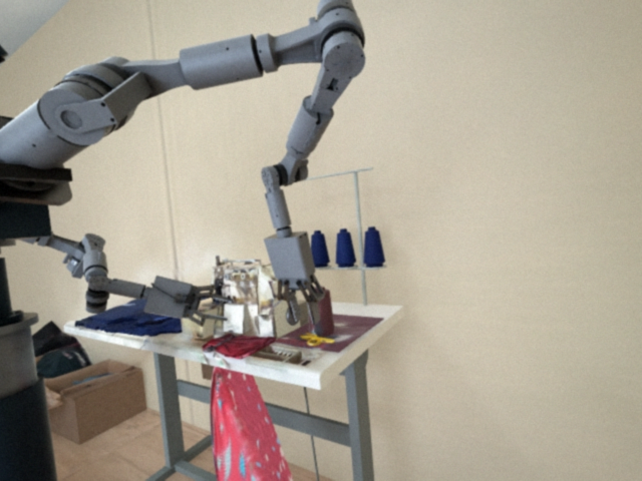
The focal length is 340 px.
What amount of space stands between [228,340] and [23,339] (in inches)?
16.38

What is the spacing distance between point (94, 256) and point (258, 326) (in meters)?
0.524

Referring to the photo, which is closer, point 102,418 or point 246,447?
point 246,447

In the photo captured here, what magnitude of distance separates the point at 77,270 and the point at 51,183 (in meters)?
0.617

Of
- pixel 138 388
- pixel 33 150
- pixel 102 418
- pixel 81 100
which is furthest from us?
pixel 138 388

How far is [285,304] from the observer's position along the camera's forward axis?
0.952 meters

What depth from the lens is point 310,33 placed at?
0.492 metres

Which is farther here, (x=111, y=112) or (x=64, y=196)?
(x=64, y=196)

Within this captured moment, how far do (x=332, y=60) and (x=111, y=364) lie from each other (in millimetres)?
2551

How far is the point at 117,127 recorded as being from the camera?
0.509 m

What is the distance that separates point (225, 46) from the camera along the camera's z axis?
0.500 meters

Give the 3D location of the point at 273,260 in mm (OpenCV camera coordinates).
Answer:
(-107, 45, 747)

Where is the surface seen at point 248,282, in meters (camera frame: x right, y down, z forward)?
(-0.208, 0.120, 0.957)

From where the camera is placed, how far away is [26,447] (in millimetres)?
656

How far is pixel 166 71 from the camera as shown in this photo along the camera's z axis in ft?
1.715

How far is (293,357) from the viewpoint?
2.593ft

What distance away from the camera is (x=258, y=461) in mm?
819

